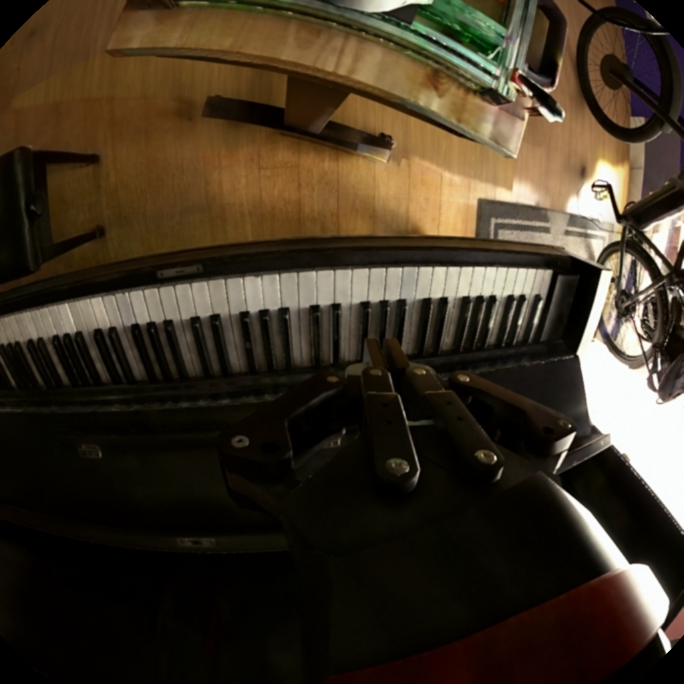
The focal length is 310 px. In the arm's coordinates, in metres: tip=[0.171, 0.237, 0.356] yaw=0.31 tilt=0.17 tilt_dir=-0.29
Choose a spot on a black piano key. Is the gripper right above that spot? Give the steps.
Black piano key: at (174, 351)
Spot straight below the gripper: (319, 254)
Gap right in the picture: about -0.212 m
Gap up in the picture: about -0.121 m
Picture right, in the arm's axes = (cos(yaw), sin(yaw)) = (cos(0.31), sin(0.31)) = (0.952, 0.305)
Picture up, in the arm's axes = (-sin(yaw), cos(yaw)) = (-0.305, 0.952)
Move = gap right * picture right + gap up * picture up = -0.212 * (0.952, 0.305) + (-0.121) * (-0.305, 0.952) = (-0.165, -0.180) m
Target = tip + move = (0.171, 0.237) + (-0.165, -0.180) = (0.006, 0.057) m
Distance to move = sqrt((-0.165)^2 + (-0.180)^2) = 0.244 m
Lined up (within 0.02 m)? 0.244 >= 0.02, so no
